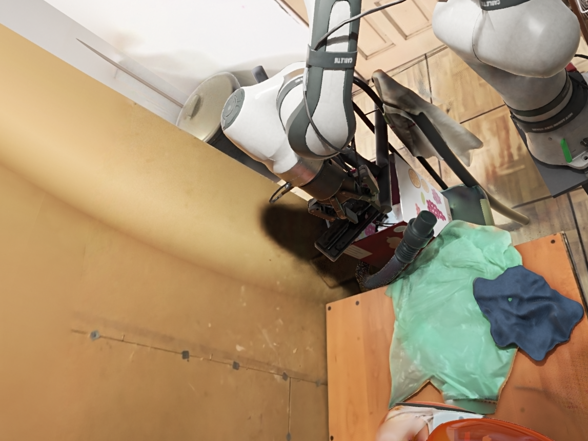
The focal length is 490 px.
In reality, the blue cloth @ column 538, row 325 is 7.5 inches wide.
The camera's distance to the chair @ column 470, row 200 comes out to 51.7 inches.
